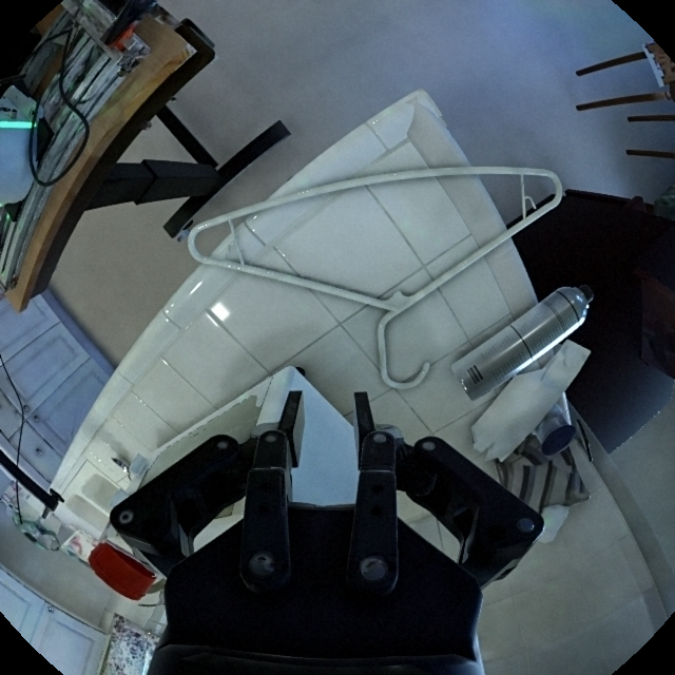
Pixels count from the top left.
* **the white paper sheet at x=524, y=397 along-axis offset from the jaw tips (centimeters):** 16.9
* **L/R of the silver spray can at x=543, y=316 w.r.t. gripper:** right
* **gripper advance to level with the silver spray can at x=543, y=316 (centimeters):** 13.4
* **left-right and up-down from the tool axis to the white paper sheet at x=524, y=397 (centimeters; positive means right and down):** +26.1, +10.5
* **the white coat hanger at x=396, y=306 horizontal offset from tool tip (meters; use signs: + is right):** +0.067
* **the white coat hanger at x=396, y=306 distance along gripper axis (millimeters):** 171
